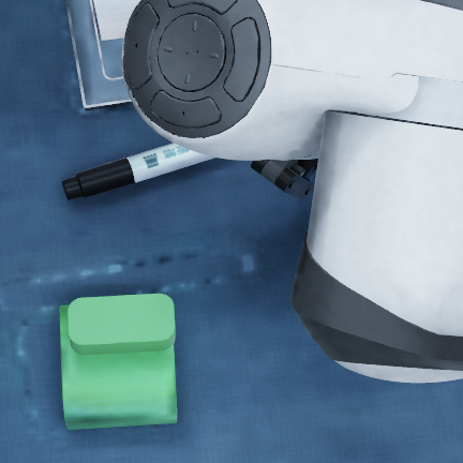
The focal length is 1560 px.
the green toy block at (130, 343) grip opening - 6.4 cm
